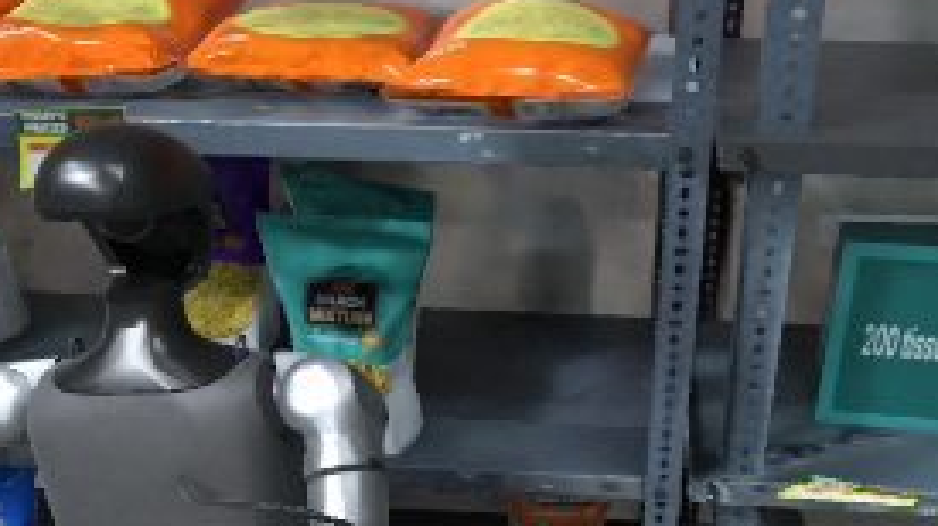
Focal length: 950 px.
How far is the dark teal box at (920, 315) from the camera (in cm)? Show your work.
Actual span ≈ 25.0 cm
Edge pixels: (918, 429), (923, 215)
Span in the image = √((923 - 918)² + (429 - 215)²) = 214 px
Depth = focal length × actual span / span in the image = 950 × 25.0 / 214 = 111.0 cm
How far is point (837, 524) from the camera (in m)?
1.588
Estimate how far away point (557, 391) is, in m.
1.195
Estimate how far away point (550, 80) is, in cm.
83.1
